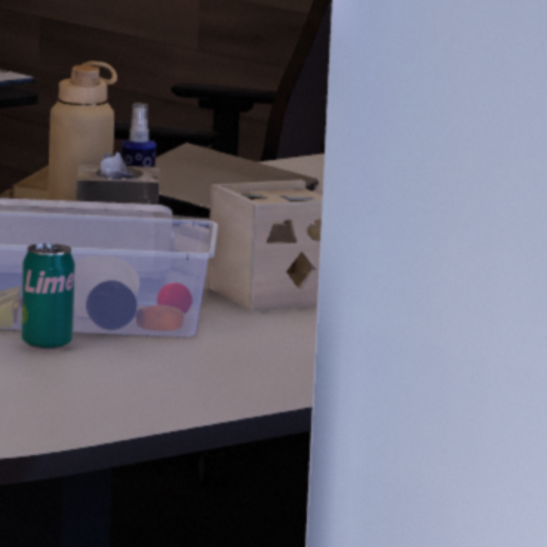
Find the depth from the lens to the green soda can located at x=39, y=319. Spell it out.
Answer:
three hundred forty-five centimetres
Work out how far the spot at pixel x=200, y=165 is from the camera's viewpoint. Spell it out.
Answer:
four hundred forty-one centimetres
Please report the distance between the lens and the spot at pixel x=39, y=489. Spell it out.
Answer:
three hundred sixty-three centimetres
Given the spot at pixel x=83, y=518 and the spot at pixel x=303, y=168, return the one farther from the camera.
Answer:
the spot at pixel x=303, y=168
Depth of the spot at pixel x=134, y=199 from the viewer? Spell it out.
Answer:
three hundred eighty-four centimetres
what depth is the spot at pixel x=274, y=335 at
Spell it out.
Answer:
three hundred fifty-eight centimetres
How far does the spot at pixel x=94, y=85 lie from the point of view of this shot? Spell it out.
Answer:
three hundred ninety-six centimetres
